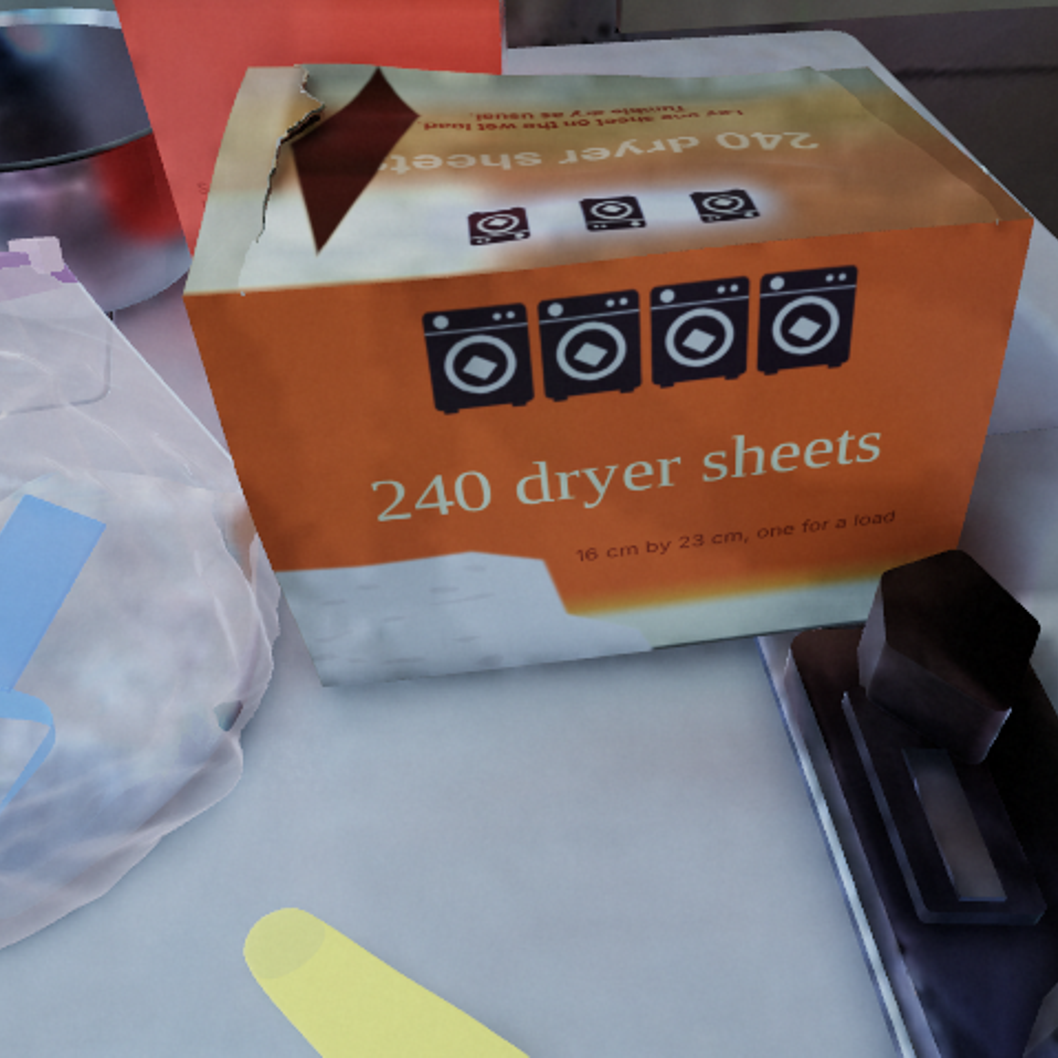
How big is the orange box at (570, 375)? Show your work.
Actual span ≈ 17.5 cm
Endpoints: (205, 374), (1000, 378)
Span in pixels = √((1000 - 205)² + (378 - 374)²) = 795 px
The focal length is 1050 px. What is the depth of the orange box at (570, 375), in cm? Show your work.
Depth = focal length · actual span / span in pixels = 1050 · 17.5 / 795 = 23.1 cm
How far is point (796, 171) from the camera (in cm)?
23.3
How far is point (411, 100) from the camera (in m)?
0.26
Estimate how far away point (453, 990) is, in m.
0.23
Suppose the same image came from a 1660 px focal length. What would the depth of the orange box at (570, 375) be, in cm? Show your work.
Depth = focal length · actual span / span in pixels = 1660 · 17.5 / 795 = 36.5 cm
